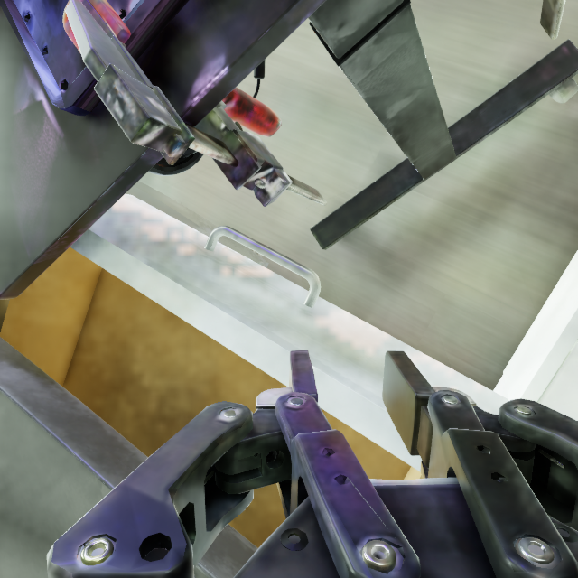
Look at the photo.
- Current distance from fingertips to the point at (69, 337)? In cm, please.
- 40.0cm
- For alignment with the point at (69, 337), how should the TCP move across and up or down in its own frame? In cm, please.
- left 24.7cm, down 9.6cm
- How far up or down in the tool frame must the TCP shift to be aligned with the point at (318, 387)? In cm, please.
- down 4.0cm
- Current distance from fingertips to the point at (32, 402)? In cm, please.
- 22.8cm
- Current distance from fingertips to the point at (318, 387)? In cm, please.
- 7.7cm
